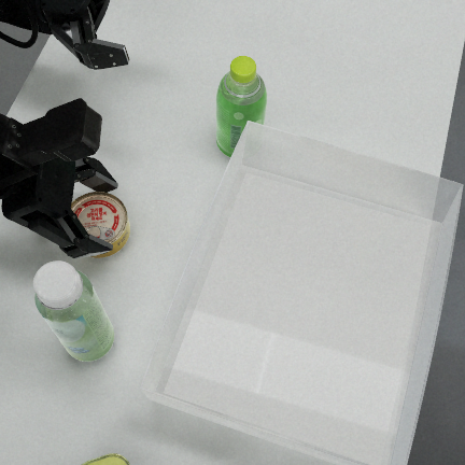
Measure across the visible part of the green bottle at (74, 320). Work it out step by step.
Actual size ~ 5.3 cm
Edge pixels: (53, 332), (102, 306)
Apparent size = sqrt((102 - 53)**2 + (332 - 306)**2) = 55 px
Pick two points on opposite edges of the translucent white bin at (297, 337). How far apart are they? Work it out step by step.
Actual size ~ 34.3 cm
Edge pixels: (268, 441), (357, 153)
Apparent size = sqrt((357 - 268)**2 + (441 - 153)**2) = 301 px
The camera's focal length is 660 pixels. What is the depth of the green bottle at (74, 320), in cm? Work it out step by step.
Distance from the camera = focal length * actual size / apparent size = 660 * 5.3 / 55 = 63.6 cm
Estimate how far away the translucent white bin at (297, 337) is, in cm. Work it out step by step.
Distance from the camera = focal length * actual size / apparent size = 660 * 34.3 / 301 = 75.2 cm
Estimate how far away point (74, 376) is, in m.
0.729
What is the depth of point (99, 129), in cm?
61.2
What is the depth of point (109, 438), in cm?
70.2
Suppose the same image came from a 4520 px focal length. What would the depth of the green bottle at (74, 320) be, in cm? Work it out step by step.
Distance from the camera = focal length * actual size / apparent size = 4520 * 5.3 / 55 = 435.6 cm
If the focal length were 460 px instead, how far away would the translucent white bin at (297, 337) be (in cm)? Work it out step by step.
Distance from the camera = focal length * actual size / apparent size = 460 * 34.3 / 301 = 52.4 cm
